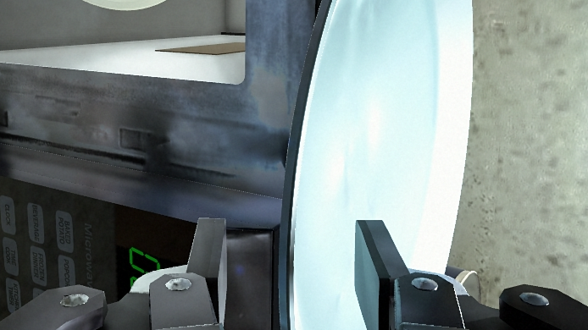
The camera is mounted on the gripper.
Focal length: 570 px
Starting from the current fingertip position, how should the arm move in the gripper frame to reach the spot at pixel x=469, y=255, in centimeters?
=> Roughly 18.3 cm to the right, 15.5 cm down and 34.4 cm forward.
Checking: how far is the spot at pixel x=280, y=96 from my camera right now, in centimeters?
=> I'd say 21.1 cm.
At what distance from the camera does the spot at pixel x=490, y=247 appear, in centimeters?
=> The depth is 51.5 cm.
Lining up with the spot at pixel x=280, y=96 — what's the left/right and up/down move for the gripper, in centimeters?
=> You'd go 0.1 cm to the left and 3.6 cm up.
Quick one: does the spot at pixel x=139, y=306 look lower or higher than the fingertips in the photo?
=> In the photo, the spot at pixel x=139, y=306 appears lower than the fingertips.
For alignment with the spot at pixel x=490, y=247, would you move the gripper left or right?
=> From what I can see, right.
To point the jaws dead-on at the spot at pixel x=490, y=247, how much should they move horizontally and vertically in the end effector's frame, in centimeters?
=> To line the gripper up with the spot at pixel x=490, y=247 in its own frame, it should move 19.8 cm to the right and 14.3 cm down.
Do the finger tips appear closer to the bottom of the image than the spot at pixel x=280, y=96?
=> Yes.
